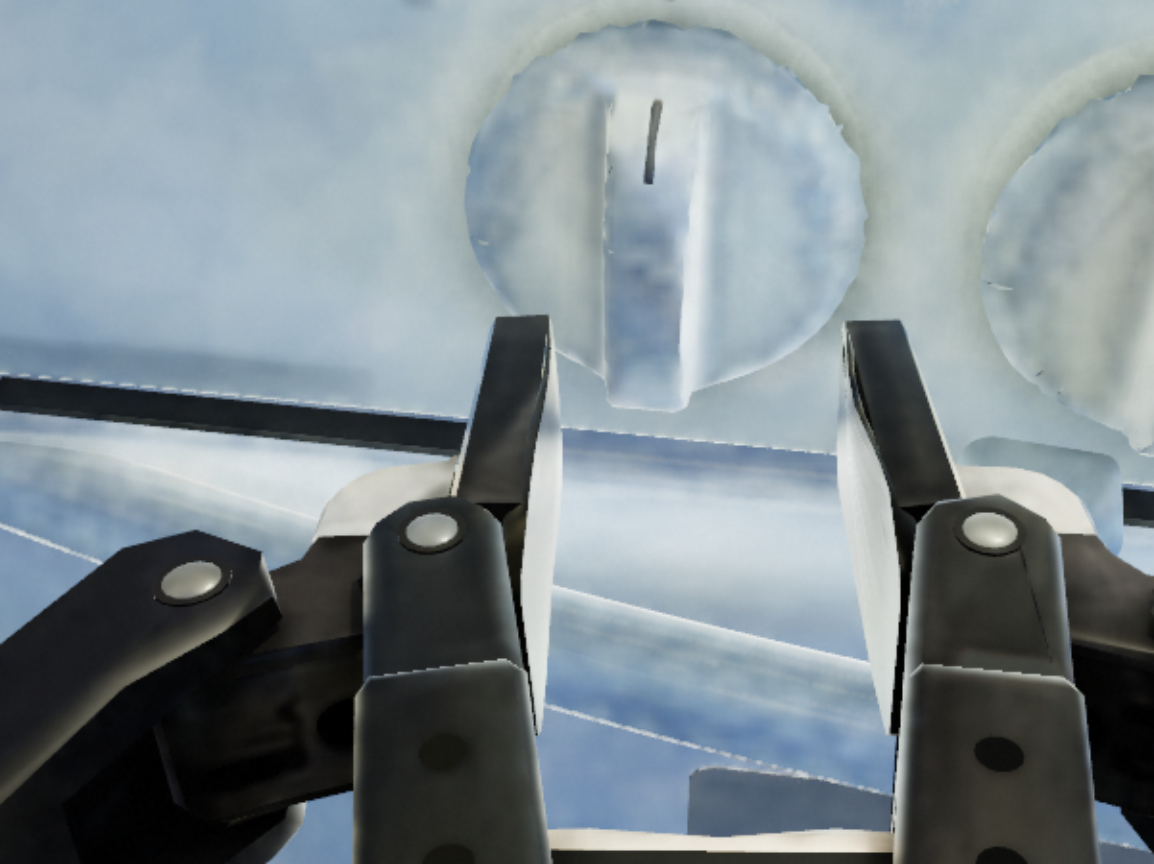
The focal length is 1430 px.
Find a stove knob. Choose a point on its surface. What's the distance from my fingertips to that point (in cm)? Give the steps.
Where the fingertips would meet: pixel (700, 391), depth ≈ 16.4 cm
Stove knob: pixel (724, 217), depth ≈ 19.7 cm
Ahead = object depth - fingertip depth = 19.7 - 16.4 = 3.3 cm
Right of the fingertips ≈ 0.4 cm
Down from the fingertips ≈ -2.2 cm
Straight-line distance = √(ahead² + right² + down²) = √(3.3² + 0.4² + (-2.2)²) = 4.0 cm
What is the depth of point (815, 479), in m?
0.263
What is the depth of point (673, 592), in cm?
28.8
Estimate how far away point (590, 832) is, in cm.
9.5
